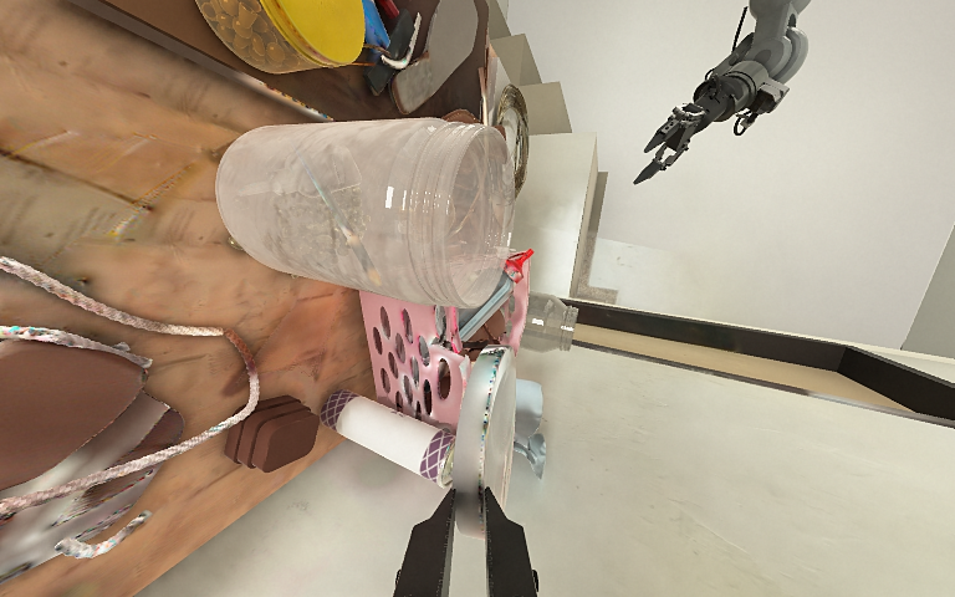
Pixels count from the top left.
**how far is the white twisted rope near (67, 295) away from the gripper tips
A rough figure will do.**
Roughly 24cm

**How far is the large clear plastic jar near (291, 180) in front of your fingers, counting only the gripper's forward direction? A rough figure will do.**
Roughly 3cm

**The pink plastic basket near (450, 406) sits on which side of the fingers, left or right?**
Left

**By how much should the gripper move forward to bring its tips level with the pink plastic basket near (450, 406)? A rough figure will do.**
Roughly 18cm

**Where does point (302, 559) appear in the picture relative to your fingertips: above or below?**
Below

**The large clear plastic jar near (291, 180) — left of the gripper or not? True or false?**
True

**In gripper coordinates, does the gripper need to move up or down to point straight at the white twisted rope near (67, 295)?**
Up

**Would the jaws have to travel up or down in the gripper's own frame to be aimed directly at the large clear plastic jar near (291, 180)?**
Up

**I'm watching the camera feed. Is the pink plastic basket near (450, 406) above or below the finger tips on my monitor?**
Above

